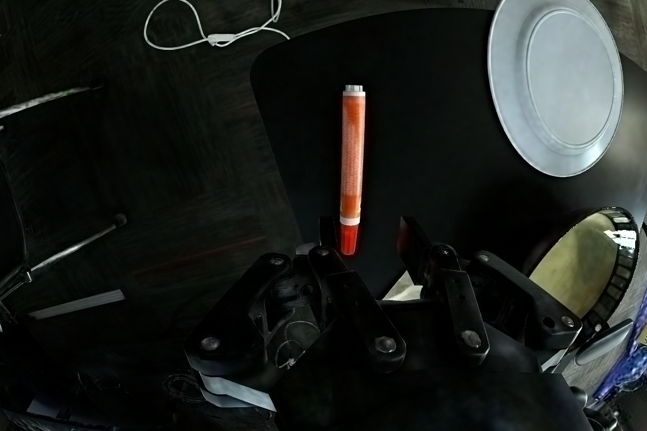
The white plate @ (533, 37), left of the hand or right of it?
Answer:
Right, no doubt.
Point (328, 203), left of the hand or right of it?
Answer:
Left, no doubt.
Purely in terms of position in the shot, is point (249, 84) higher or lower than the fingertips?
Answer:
In the shot, point (249, 84) appears higher than the fingertips.
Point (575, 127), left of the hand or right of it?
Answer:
Right, no doubt.
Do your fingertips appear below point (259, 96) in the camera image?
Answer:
Yes.
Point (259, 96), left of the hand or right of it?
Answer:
Left, no doubt.
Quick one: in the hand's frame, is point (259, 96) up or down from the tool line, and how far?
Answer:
The gripper's vertical error to point (259, 96), expressed in its own frame, is 7.1 cm up.
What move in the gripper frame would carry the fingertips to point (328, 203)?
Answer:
The gripper should go 1.6 cm left, 1.3 cm down and 7.5 cm forward.
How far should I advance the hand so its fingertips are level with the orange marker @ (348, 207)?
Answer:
About 5.9 cm, forward only.
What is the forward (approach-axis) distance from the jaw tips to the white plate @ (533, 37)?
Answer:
I'd say 6.2 cm.
